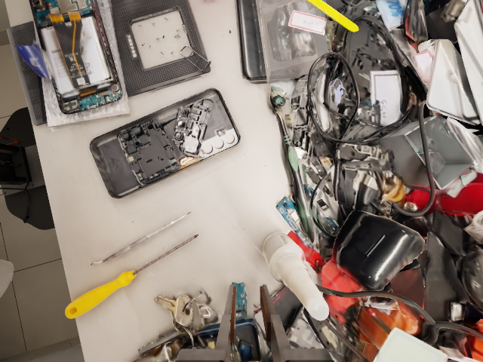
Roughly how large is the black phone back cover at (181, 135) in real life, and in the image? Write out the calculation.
Real size ≈ 17.4 cm
Opposite edges: (99, 172), (230, 114)
Apparent size = √((230 - 99)² + (172 - 114)²) = 143 px
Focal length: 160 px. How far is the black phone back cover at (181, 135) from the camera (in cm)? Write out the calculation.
Depth = focal length × real size / apparent size = 160 × 17.4 / 143 = 19.5 cm
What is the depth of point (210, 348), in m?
0.091
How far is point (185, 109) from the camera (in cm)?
20.1
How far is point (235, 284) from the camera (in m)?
0.193
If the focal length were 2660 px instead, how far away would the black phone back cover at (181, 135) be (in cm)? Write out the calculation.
Depth = focal length × real size / apparent size = 2660 × 17.4 / 143 = 323.7 cm
